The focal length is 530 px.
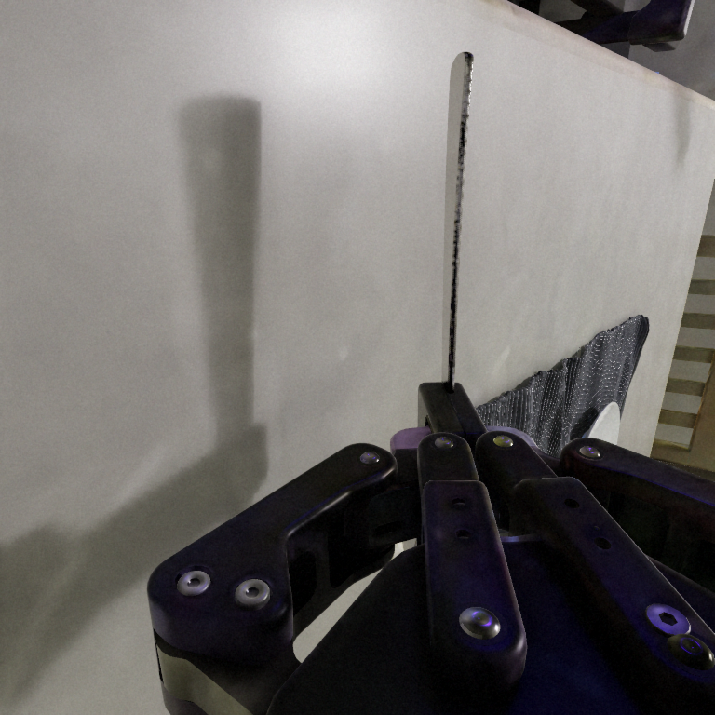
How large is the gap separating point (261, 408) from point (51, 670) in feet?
0.27

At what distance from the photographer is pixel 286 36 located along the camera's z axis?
0.14 metres

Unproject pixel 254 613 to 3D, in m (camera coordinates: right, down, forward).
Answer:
(-0.015, 0.038, 0.078)

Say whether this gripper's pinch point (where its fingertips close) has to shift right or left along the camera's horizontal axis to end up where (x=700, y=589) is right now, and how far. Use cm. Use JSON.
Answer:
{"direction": "right", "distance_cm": 2.9}

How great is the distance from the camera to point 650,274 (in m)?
0.56

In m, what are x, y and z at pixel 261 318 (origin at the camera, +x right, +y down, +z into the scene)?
(-0.028, -0.011, 0.154)

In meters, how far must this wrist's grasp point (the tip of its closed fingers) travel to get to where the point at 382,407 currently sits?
0.05

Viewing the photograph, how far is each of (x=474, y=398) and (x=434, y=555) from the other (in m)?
0.21

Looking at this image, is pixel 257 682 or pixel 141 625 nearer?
pixel 257 682

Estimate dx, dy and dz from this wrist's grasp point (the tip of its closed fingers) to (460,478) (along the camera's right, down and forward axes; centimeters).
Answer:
(-0.5, 0.9, -6.1)

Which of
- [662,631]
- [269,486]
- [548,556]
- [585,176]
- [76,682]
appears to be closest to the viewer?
[662,631]

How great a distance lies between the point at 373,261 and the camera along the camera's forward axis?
18.9 centimetres

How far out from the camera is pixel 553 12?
156.0 cm

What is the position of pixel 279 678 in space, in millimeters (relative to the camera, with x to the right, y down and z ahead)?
(-11, 47, 77)

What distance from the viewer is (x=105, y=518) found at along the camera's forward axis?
13.0 cm

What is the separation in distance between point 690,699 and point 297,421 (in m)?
0.13

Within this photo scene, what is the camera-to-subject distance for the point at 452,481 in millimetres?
102

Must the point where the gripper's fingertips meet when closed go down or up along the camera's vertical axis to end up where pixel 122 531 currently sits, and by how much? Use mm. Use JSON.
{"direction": "down", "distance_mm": 28}

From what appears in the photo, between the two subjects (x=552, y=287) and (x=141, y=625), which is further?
(x=552, y=287)

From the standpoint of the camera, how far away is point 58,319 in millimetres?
111

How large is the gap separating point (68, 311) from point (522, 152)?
22.4cm

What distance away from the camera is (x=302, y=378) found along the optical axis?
17.4cm

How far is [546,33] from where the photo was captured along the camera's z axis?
250 millimetres

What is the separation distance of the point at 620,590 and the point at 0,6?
0.451 ft

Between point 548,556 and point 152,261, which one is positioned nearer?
point 548,556

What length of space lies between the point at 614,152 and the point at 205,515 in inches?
14.38

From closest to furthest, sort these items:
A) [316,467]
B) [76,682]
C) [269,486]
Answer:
[316,467], [76,682], [269,486]
